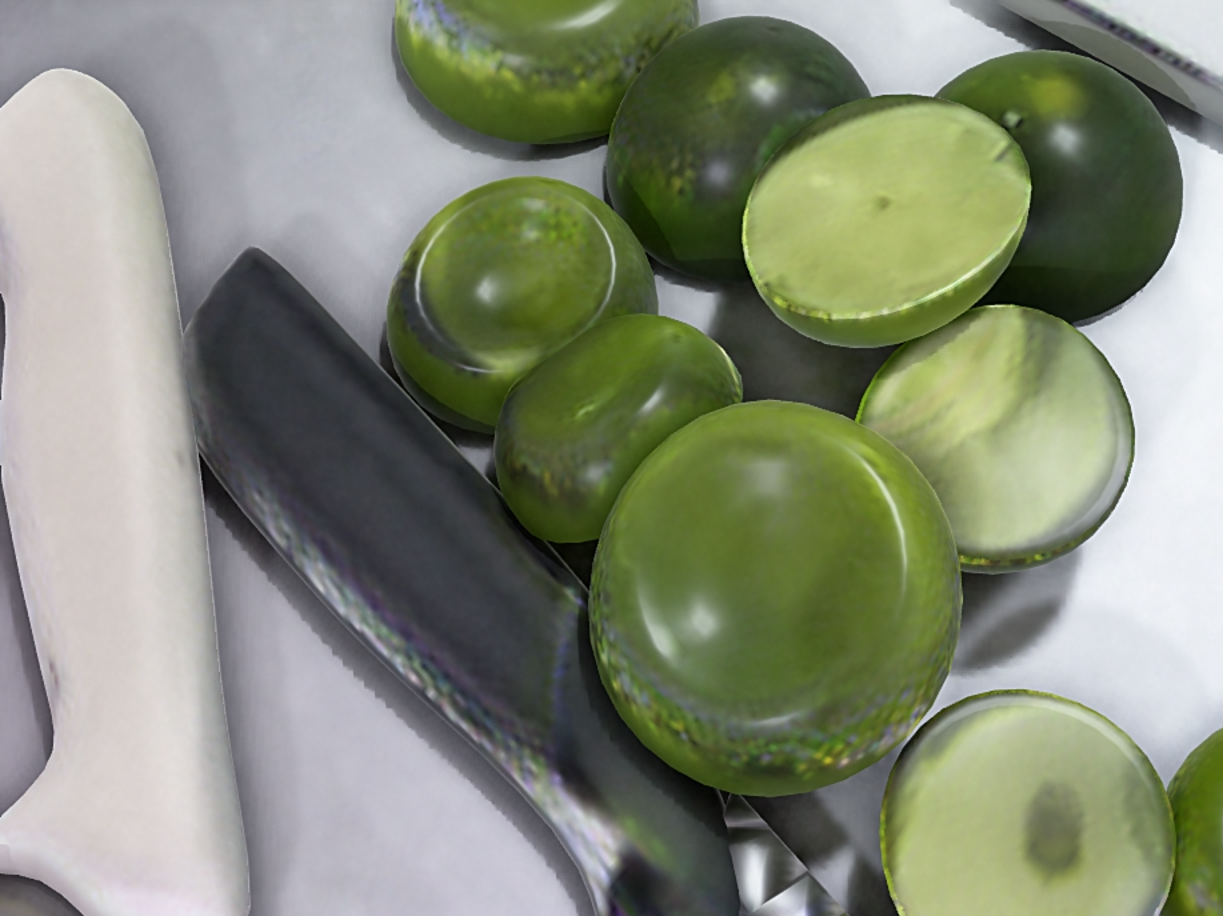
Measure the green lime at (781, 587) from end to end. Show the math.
Actual size ≈ 5.4 cm
Endpoints: (687, 775), (863, 425)
Size in the image = sqrt((863 - 687)^2 + (775 - 425)^2) = 392 px
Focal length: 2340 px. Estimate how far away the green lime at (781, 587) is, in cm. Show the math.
Distance = focal length * actual size / size in the image = 2340 * 5.4 / 392 = 32.2 cm
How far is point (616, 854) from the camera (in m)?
0.33
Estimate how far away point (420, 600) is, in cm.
34.0
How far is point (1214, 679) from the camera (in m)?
0.35
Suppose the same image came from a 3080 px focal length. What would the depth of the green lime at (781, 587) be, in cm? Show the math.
Distance = focal length * actual size / size in the image = 3080 * 5.4 / 392 = 42.4 cm
